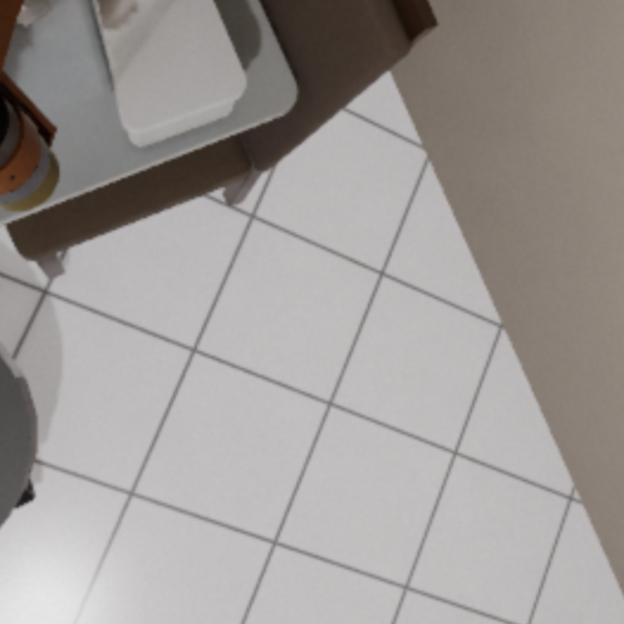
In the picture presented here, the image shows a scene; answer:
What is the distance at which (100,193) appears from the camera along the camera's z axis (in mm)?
1578

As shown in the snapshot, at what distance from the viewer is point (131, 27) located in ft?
3.921

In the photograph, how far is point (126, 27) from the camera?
3.917 feet

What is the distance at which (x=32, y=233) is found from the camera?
1549 mm

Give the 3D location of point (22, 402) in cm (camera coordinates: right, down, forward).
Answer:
(-52.6, 16.4, 166.4)

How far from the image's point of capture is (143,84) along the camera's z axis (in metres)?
1.193

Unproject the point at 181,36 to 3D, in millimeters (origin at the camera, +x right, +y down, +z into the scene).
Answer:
(-175, -377, 1208)

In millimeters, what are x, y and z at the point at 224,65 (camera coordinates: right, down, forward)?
(-119, -342, 1217)

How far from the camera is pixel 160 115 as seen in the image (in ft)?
3.918

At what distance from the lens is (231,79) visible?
3.995 feet

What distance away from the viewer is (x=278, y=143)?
1.524 m

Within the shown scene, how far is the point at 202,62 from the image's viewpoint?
3.974ft
